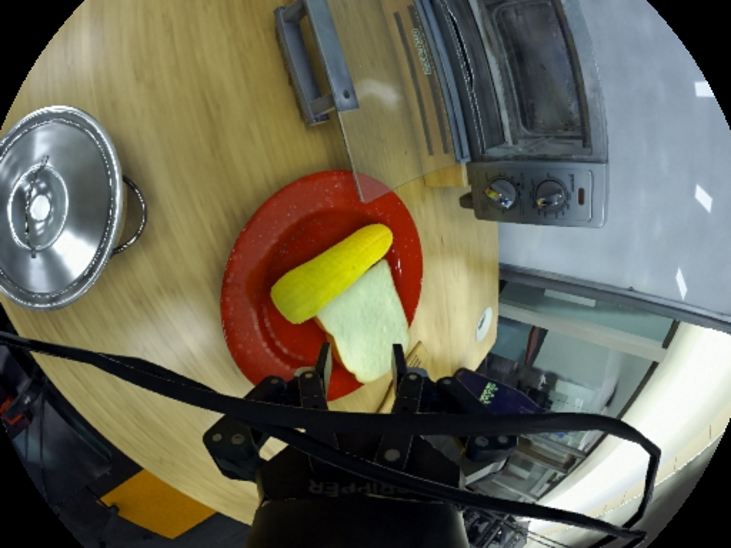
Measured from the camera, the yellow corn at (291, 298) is 0.217 m away.
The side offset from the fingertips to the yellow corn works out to 0.058 m left.
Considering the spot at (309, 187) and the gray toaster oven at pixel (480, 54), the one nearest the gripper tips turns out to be the spot at (309, 187).
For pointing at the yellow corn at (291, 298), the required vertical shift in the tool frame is up.
